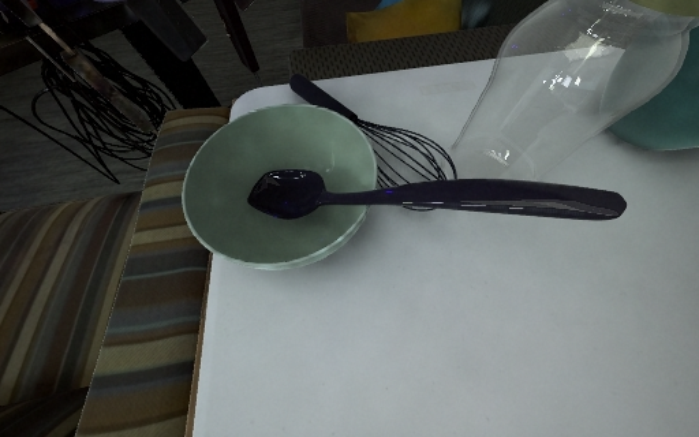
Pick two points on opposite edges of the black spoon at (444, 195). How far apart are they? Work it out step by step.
True span ≈ 25.2 cm
Edges: (249, 194), (620, 196)
Span in pixels = √((620 - 249)² + (196 - 194)²) = 371 px
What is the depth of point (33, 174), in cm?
114.6
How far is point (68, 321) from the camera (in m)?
0.430
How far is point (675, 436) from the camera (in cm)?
16.1
